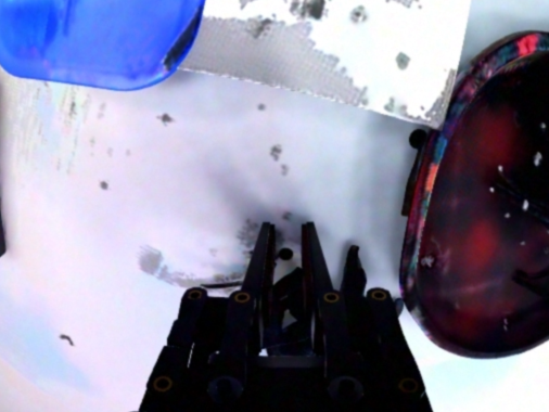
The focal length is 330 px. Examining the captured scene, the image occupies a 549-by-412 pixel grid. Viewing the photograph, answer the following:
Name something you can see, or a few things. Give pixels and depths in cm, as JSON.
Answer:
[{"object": "blue lid", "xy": [88, 18], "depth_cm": 11.6}, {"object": "long white box", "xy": [273, 17], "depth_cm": 11.6}]

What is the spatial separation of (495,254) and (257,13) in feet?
0.735

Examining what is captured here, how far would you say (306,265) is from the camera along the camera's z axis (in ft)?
0.522

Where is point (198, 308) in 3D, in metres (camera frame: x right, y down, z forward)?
(-0.030, 0.040, 0.122)

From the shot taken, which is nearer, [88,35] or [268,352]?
[88,35]

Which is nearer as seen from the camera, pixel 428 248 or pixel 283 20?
pixel 283 20

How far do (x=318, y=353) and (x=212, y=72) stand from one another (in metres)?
0.128

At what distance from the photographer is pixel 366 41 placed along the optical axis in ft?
0.385

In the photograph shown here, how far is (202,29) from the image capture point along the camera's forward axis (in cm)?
11.9

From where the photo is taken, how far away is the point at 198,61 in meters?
0.125

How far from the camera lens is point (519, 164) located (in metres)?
0.175

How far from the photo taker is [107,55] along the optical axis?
12.4 cm

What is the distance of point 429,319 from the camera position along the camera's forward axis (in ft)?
0.634

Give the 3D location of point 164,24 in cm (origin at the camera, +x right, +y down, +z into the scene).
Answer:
(-4.7, -7.5, 11.8)

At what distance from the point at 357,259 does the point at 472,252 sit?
8.7cm

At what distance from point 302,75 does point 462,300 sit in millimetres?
213

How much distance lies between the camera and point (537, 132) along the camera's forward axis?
16.0 cm

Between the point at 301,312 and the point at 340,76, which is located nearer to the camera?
the point at 340,76
